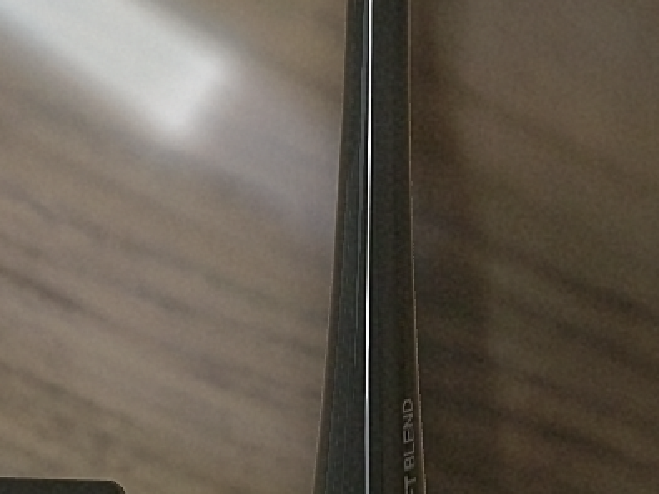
Work out how far the point at [420, 25] is from the camera's viewpoint.
[a] 0.338 meters
[b] 0.156 meters
[c] 0.072 meters
[d] 0.732 meters
=> [b] 0.156 meters
Along the viewing direction, how far away is the point at [163, 162]?
[a] 0.060 meters
[b] 0.161 meters
[c] 0.098 meters
[d] 0.265 meters
=> [b] 0.161 meters
0.3 meters: is the point at [586, 451] farther than that from the camera?
[a] No
[b] Yes
=> [a] No
Can you estimate how far the point at [450, 40] is from the point at [496, 398]?
[a] 0.049 meters
[b] 0.027 meters
=> [a] 0.049 meters
